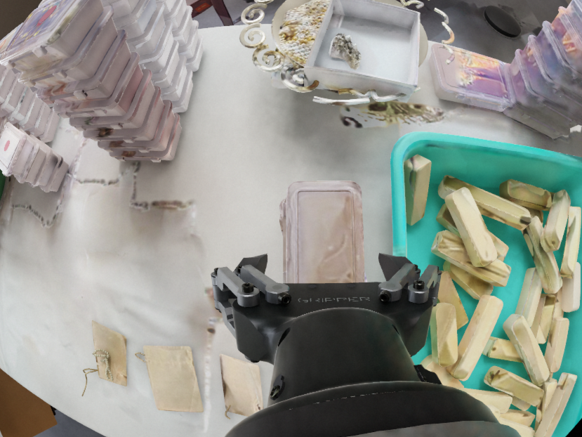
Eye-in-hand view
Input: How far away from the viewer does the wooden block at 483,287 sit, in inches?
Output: I'd estimate 11.2 inches.
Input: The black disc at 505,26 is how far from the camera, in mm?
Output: I'd estimate 1032 millimeters.
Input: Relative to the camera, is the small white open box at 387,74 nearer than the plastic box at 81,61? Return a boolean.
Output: False
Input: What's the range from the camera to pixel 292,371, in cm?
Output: About 6.7 centimeters from the camera.
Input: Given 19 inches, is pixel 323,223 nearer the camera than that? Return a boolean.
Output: True
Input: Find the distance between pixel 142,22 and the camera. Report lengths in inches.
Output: It's 8.4 inches away.
